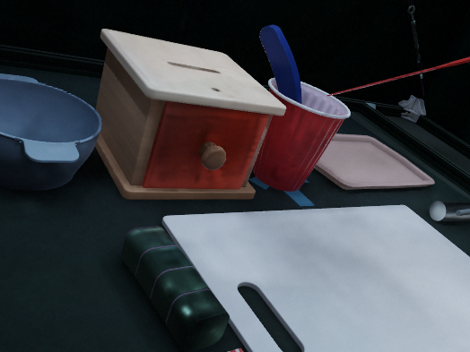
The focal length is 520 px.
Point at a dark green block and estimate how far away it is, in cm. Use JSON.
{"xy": [185, 300], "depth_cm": 34.6}
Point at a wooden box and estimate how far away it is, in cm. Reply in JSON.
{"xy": [145, 95], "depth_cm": 43.6}
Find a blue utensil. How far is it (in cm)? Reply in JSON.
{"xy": [279, 66], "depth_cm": 59.2}
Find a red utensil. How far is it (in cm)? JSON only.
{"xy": [452, 64], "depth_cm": 50.0}
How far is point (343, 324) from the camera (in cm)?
42.8
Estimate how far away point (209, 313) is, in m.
0.34
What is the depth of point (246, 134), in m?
0.52
